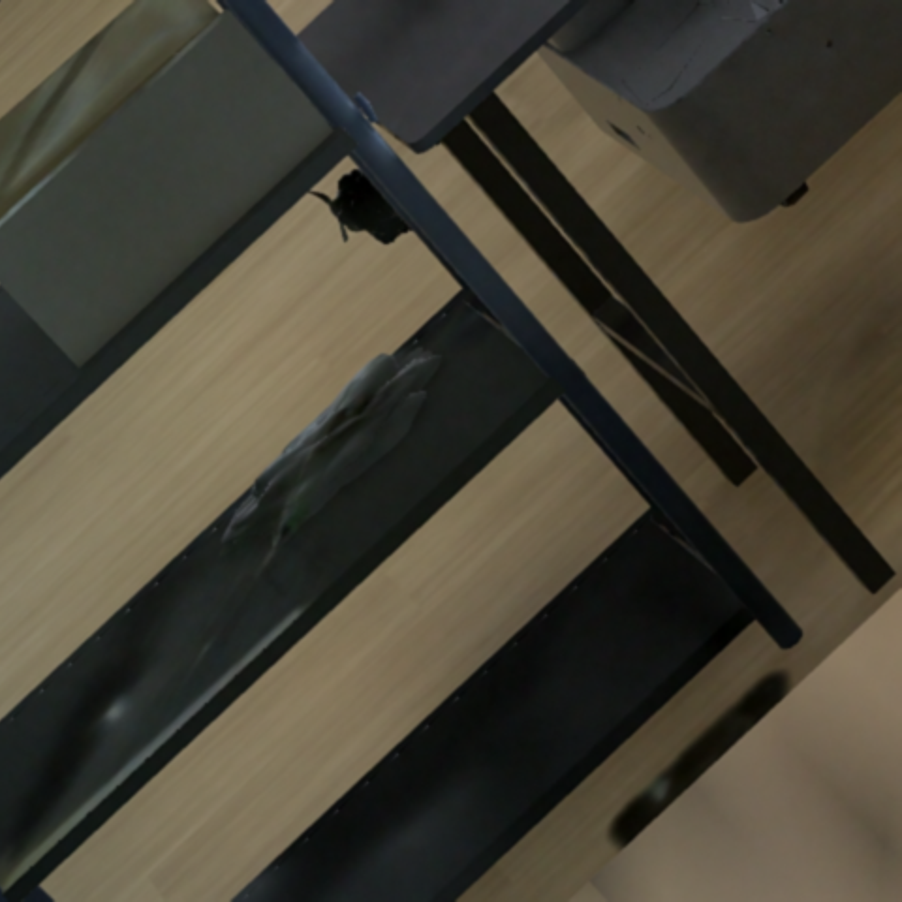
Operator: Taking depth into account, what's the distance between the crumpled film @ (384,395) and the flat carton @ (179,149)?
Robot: Approx. 0.49 m.
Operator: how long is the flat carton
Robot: Approx. 0.33 m.
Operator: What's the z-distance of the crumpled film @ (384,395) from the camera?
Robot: Approx. 4.35 m.
